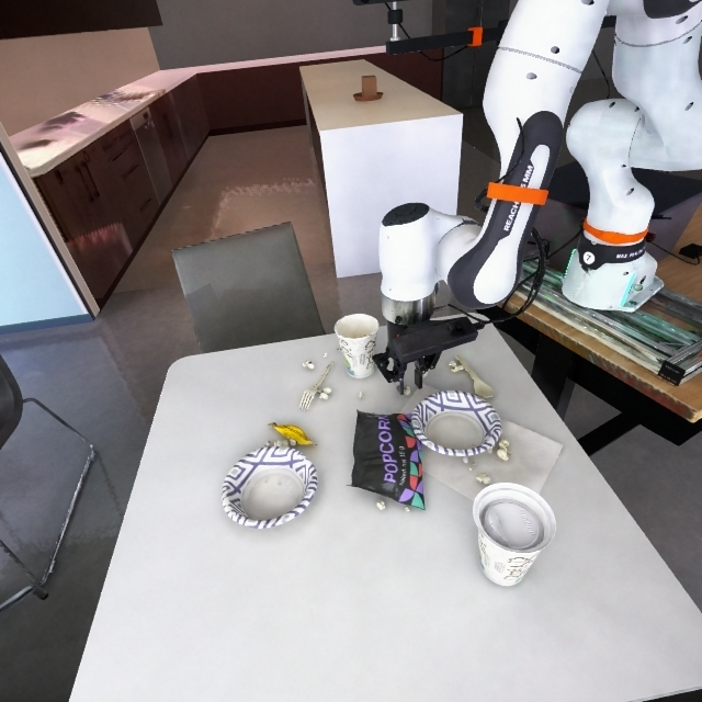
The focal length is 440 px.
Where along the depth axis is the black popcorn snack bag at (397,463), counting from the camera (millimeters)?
688 mm

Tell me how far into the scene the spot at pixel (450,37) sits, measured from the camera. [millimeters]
996 mm

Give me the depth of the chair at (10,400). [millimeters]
1435 mm

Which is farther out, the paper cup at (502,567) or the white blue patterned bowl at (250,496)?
The white blue patterned bowl

